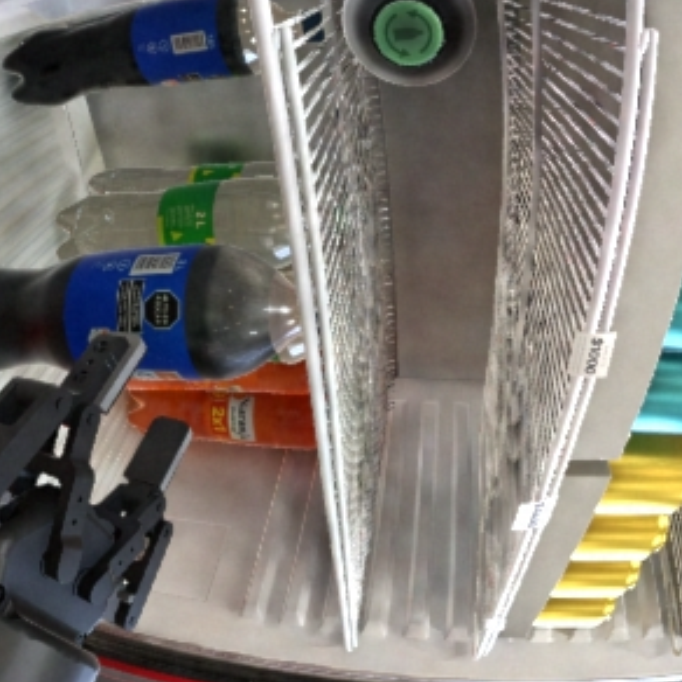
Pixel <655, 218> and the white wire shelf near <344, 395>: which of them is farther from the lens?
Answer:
white wire shelf near <344, 395>
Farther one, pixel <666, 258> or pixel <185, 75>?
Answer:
pixel <185, 75>
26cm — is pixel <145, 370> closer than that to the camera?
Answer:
no
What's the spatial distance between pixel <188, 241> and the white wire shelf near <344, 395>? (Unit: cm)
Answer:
25.8
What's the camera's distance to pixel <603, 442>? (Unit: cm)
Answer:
31.2
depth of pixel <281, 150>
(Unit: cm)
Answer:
20.2
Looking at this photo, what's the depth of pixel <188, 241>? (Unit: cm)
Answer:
51.8
